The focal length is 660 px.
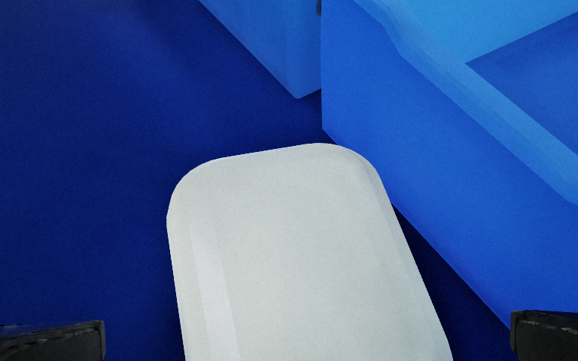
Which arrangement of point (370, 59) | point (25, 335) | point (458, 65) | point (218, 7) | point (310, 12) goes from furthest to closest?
point (218, 7), point (310, 12), point (370, 59), point (458, 65), point (25, 335)

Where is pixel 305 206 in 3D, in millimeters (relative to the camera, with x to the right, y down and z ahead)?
(3, 4, 113)

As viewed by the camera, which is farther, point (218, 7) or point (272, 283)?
point (218, 7)

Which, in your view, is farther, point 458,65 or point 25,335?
point 458,65

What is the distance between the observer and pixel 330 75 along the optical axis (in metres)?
0.14

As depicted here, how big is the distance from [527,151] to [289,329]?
1.68 inches

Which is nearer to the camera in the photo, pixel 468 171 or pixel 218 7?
pixel 468 171

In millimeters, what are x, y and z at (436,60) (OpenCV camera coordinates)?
(22, -18, 100)

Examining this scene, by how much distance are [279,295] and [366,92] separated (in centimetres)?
4.5

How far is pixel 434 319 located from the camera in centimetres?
10.3

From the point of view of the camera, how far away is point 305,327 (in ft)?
0.33

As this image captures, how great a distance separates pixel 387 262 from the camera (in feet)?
0.35

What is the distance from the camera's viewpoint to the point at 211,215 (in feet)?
0.37

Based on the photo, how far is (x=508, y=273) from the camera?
112 millimetres

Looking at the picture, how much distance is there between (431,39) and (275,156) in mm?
36

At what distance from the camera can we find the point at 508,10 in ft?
0.53

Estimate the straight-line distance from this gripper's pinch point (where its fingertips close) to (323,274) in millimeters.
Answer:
15

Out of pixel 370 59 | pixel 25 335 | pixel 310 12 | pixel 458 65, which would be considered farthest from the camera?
pixel 310 12

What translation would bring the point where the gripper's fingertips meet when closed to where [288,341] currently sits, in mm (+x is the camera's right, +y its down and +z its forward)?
(-2, 3, 6)

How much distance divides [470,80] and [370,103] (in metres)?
0.03

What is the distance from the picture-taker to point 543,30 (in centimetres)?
17.3

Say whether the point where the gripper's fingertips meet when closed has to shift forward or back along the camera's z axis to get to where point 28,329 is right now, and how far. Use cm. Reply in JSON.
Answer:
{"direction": "back", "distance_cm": 1.9}

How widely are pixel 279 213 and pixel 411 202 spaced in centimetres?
3.2

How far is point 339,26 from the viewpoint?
124 mm

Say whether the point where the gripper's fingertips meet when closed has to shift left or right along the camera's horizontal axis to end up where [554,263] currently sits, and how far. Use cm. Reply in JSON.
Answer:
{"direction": "right", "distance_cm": 3.8}

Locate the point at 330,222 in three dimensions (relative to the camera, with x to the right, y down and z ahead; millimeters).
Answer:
(7, 7, 111)

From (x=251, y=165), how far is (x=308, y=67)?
42mm
